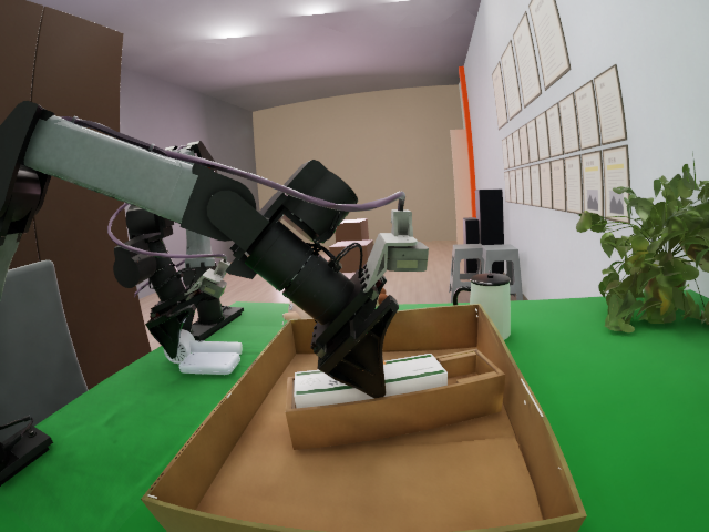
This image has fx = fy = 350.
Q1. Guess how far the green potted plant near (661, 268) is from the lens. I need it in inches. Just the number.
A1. 21.2

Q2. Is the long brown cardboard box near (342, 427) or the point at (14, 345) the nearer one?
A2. long brown cardboard box near (342, 427)

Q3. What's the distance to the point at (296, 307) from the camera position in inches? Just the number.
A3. 28.5

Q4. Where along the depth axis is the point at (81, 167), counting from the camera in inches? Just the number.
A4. 9.7

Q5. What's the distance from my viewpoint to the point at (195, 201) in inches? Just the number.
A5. 11.4

